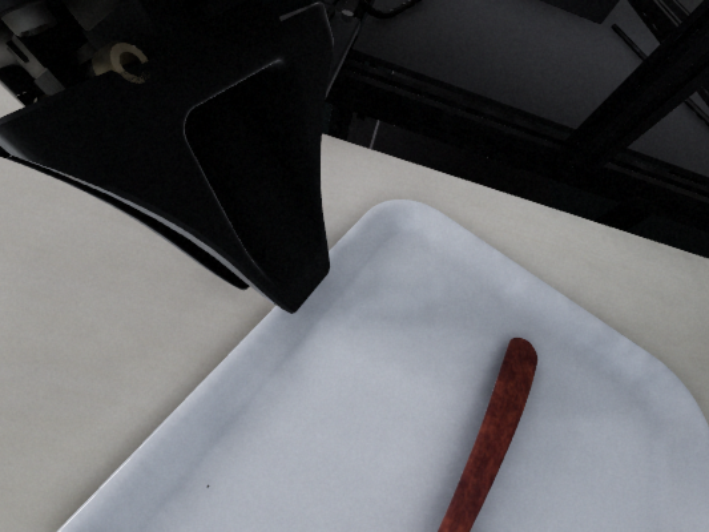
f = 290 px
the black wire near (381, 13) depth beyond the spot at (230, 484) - 7.9 inches.
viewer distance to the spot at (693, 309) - 7.7 inches.
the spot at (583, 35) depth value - 17.1 inches.
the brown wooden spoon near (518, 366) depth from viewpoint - 5.3 inches.
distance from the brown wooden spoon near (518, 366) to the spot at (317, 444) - 3.8 inches.
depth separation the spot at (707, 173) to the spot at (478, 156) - 11.9 inches.
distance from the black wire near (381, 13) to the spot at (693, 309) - 14.6 inches.
